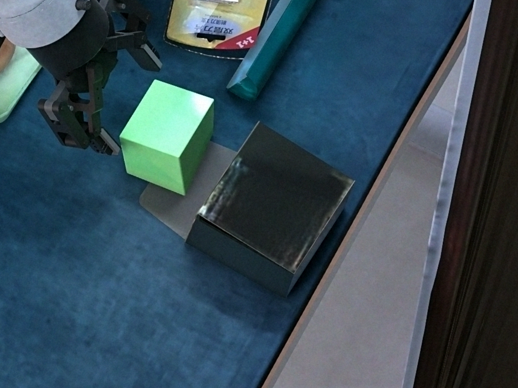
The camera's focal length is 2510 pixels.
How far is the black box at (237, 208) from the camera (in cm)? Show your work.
True size ≈ 13.4 cm
Edge pixels: (208, 255), (283, 136)
Size in pixels = √((283 - 208)² + (255 - 136)²) = 141 px
Depth = focal length · true size / size in pixels = 2510 · 13.4 / 141 = 238.5 cm
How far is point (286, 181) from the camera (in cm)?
224.9
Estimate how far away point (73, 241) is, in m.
2.327
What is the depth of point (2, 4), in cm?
212.5
